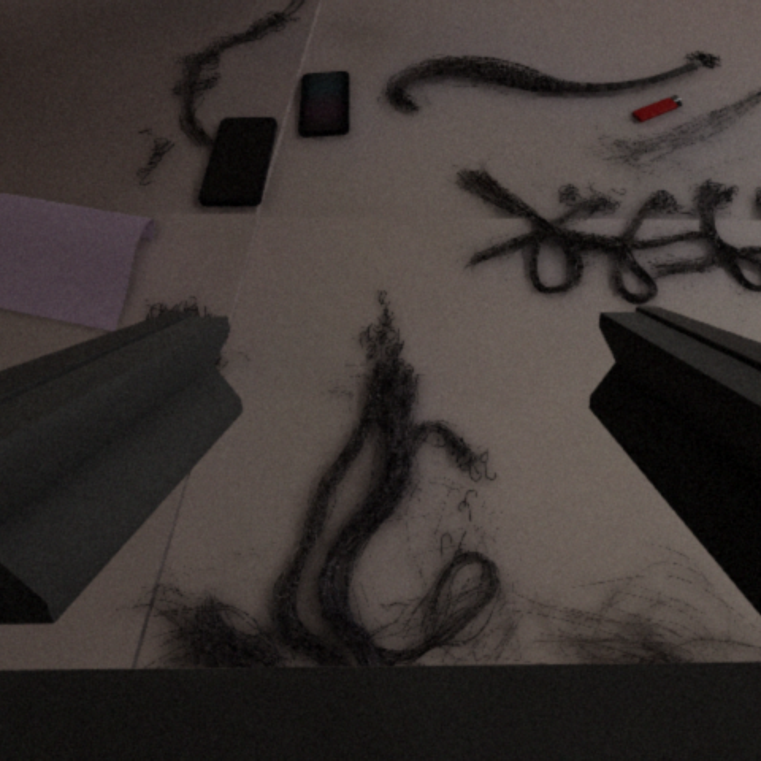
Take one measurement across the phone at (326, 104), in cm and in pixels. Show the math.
Actual size ~ 7.3 cm
Endpoints: (299, 104), (349, 104)
Size in the image = 349 - 299 = 50 px
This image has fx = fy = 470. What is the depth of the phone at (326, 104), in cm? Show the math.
Depth = focal length * actual size / size in the image = 470 * 7.3 / 50 = 68.6 cm
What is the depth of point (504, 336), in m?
0.50
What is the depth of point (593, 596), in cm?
39.2
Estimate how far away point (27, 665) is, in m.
0.38
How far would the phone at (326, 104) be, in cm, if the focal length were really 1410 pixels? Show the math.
Depth = focal length * actual size / size in the image = 1410 * 7.3 / 50 = 205.9 cm
